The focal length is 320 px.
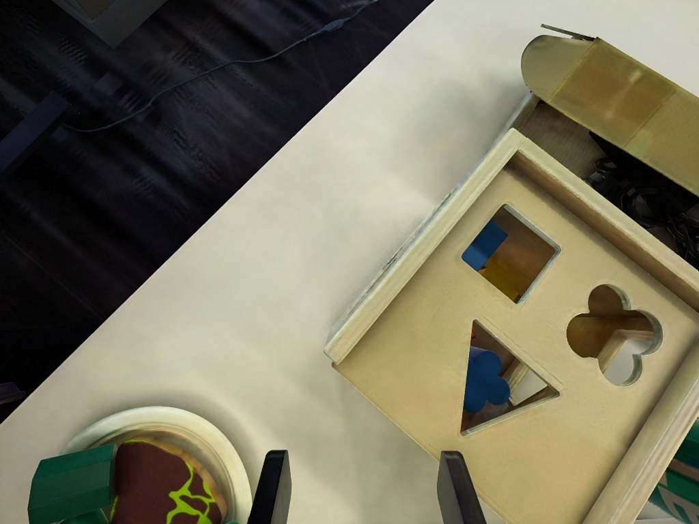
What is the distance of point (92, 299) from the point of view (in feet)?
3.240

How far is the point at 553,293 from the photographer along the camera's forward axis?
0.150m

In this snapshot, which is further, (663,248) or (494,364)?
(494,364)

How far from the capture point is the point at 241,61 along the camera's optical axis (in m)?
1.129

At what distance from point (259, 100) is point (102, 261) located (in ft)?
2.414

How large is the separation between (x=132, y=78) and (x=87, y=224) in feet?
1.737

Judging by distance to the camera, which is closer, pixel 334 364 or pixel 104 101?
pixel 334 364

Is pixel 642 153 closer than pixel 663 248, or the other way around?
pixel 663 248

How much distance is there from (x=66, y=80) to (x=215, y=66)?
50.2 centimetres

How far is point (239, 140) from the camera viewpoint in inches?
42.94

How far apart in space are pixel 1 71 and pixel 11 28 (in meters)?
0.171

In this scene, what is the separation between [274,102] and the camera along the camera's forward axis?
3.670 feet

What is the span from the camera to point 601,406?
0.143 meters

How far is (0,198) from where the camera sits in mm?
1024

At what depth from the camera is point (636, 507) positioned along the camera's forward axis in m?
0.127

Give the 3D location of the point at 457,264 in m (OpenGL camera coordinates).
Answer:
(0.050, -0.001, -0.150)

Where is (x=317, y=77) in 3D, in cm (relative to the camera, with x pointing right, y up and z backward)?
(-11.5, 65.8, -114.1)
